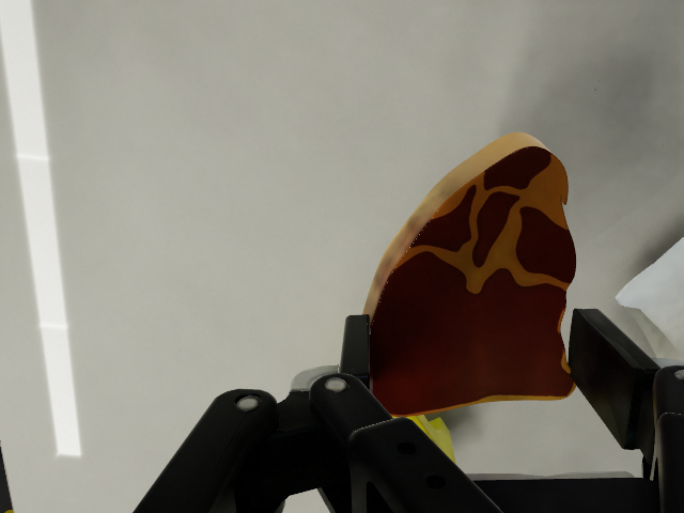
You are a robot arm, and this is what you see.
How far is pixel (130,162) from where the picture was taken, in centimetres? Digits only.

22.0

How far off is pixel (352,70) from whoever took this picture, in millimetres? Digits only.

203

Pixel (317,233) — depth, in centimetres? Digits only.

23.3

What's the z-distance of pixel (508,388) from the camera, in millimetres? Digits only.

163

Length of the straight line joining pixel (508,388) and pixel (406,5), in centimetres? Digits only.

13.5

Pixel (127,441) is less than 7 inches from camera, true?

No.

